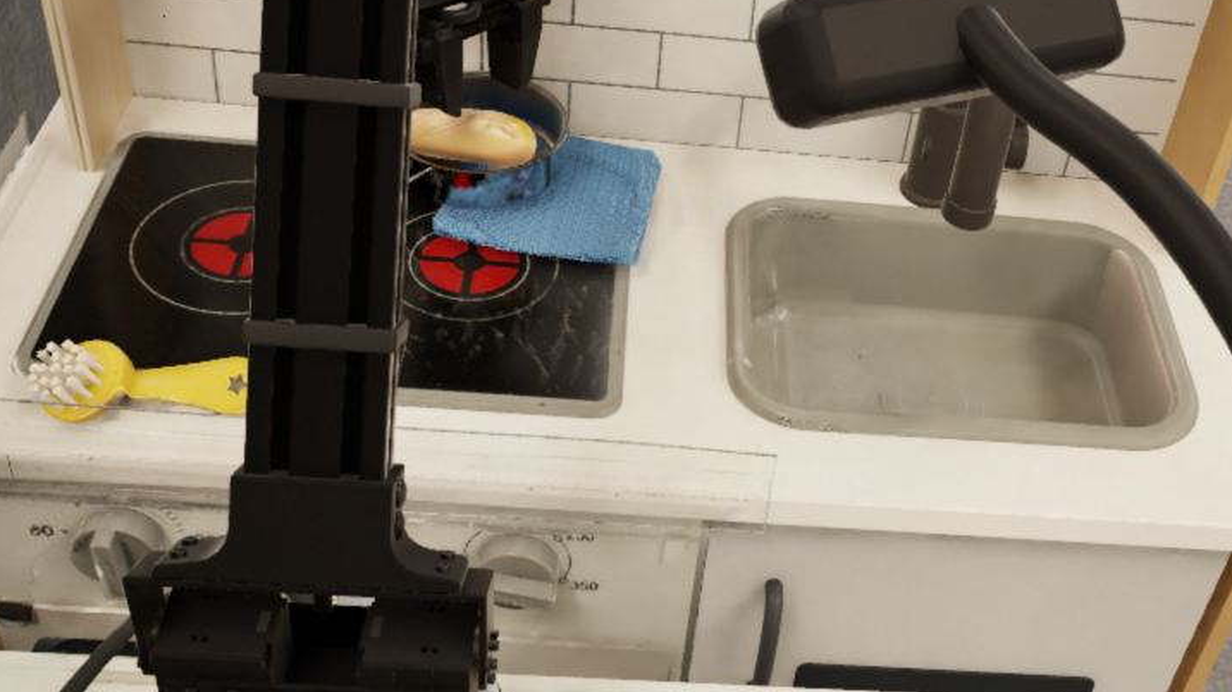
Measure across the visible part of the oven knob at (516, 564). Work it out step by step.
True size ≈ 3.6 cm
Edges: (514, 609), (518, 534)
Apparent size = √((518 − 514)² + (609 − 534)²) = 75 px
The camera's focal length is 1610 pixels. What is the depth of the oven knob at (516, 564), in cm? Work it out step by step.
Depth = focal length × true size / apparent size = 1610 × 3.6 / 75 = 77.3 cm
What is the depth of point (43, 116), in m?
1.12
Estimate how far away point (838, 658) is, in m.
0.83
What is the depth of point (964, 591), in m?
0.80
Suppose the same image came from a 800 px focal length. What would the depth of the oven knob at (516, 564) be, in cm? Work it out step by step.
Depth = focal length × true size / apparent size = 800 × 3.6 / 75 = 38.4 cm
